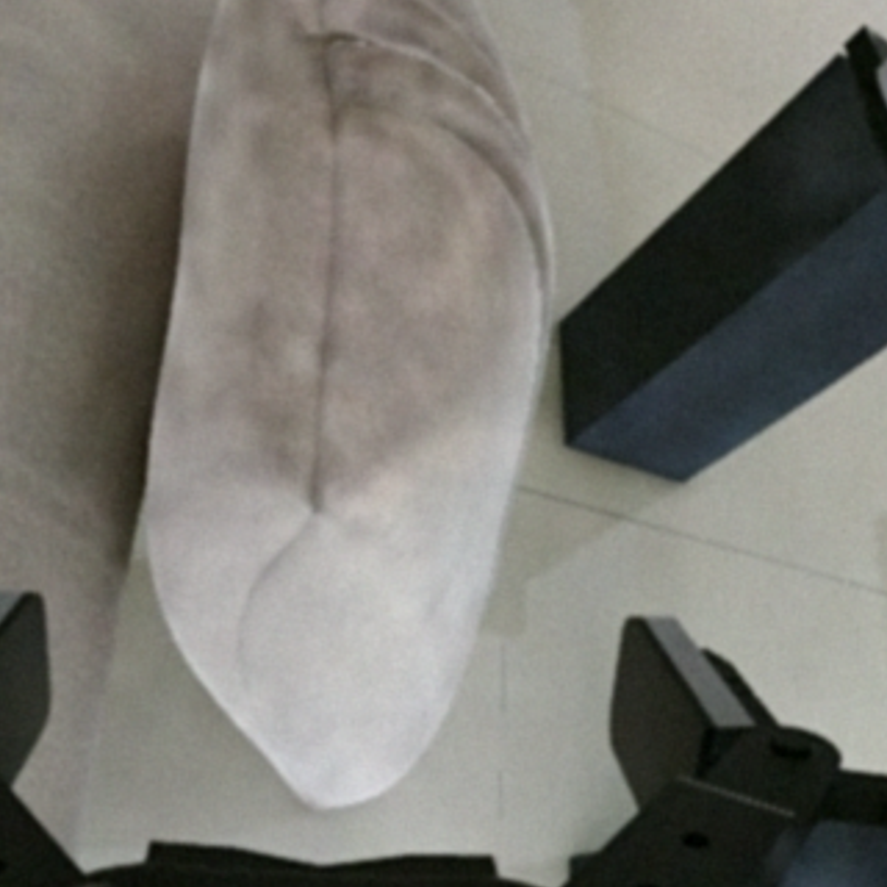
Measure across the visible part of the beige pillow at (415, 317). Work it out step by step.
True size ≈ 10.8 cm
Endpoints: (177, 286), (548, 335)
Apparent size = sqrt((548 - 177)^2 + (335 - 286)^2) = 374 px
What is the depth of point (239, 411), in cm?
21.1
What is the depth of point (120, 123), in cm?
35.8
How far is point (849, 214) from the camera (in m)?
0.605
